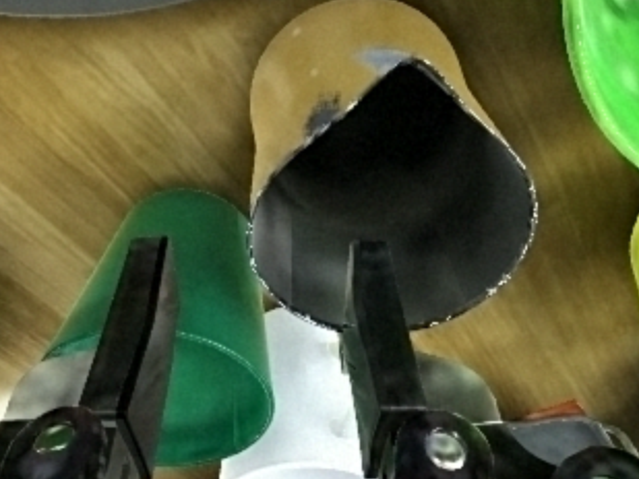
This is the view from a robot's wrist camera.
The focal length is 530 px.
The metal pitcher located at (367,145) — depth? [centimeters]
20.5cm

Can you tell how far the surface at (501,325) is from the camera? [centimeters]
28.2cm

What distance is the surface at (67,155) from the camera at? [centimeters]
20.2cm

distance from camera to the surface at (46,475)? [centimeters]
6.3cm

What's the spatial distance between the surface at (501,325) and the surface at (46,475)? [centimeters]
25.3cm

How far away from the viewer does the surface at (637,327) sit? [centimeters]
28.9cm

If you measured straight from the metal pitcher located at (367,145) to the surface at (321,331) with a ruler, what would you get? [centimeters]
9.1cm

The surface at (637,327) to the surface at (375,91), how far? [centimeters]
19.8cm

